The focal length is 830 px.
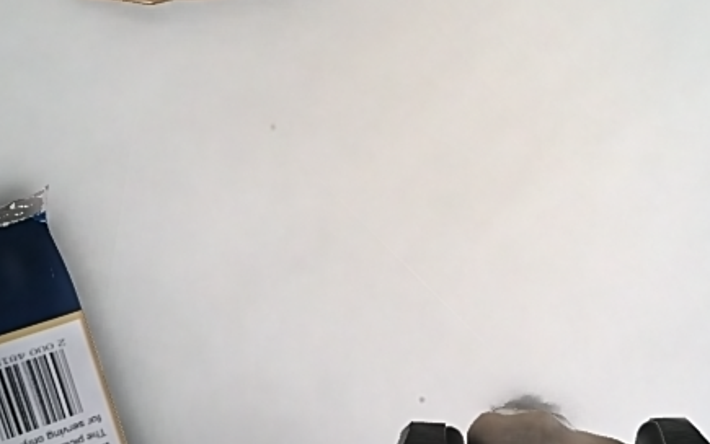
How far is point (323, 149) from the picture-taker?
28.2 centimetres

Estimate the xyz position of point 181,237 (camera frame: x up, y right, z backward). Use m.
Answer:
(-0.005, -0.054, -0.279)

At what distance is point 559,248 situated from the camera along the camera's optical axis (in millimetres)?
286

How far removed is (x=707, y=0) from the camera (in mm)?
289

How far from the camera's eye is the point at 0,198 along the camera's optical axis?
0.906 ft

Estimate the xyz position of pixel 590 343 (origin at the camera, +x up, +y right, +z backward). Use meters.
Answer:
(-0.043, 0.084, -0.287)

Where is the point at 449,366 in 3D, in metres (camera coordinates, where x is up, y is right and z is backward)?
(-0.050, 0.034, -0.284)

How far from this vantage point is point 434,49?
0.283 meters

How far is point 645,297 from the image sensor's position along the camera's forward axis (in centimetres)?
28.8

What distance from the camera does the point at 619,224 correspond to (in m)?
0.288

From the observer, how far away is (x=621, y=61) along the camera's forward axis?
287mm

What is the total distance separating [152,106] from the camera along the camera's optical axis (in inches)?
10.96
